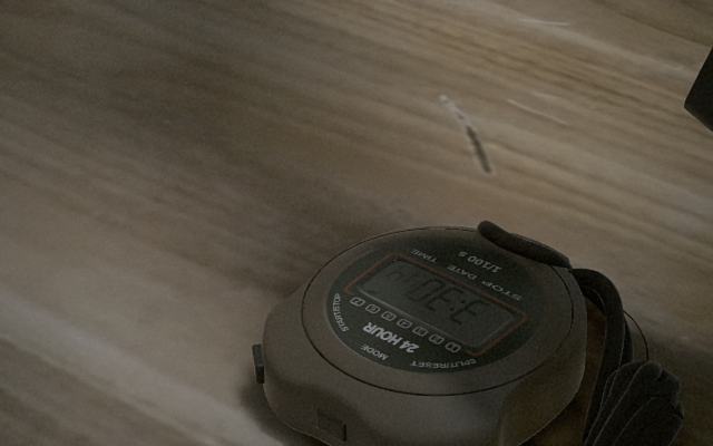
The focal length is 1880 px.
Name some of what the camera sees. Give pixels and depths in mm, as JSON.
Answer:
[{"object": "handheld digital stopwatch", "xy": [416, 379], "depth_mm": 366}]

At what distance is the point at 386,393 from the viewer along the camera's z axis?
0.365 m

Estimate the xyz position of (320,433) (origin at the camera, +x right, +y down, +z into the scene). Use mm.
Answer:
(-7, 42, 376)

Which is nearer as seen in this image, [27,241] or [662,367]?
[662,367]

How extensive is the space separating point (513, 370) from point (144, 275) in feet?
0.328

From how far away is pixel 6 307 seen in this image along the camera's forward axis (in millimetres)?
419

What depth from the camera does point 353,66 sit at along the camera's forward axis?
50.2cm

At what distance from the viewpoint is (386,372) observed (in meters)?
0.368

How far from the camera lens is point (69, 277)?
427 millimetres

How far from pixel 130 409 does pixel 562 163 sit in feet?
0.434

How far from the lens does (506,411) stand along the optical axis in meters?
0.365

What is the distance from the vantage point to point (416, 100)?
48.7 cm

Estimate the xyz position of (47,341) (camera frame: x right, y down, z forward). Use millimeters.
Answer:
(-67, 26, 408)

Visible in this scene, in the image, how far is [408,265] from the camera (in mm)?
396

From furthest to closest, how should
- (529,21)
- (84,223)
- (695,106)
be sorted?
(529,21) → (84,223) → (695,106)

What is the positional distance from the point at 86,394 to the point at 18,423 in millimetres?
16

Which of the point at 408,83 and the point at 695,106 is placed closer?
the point at 695,106

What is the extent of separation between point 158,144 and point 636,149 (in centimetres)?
11.9
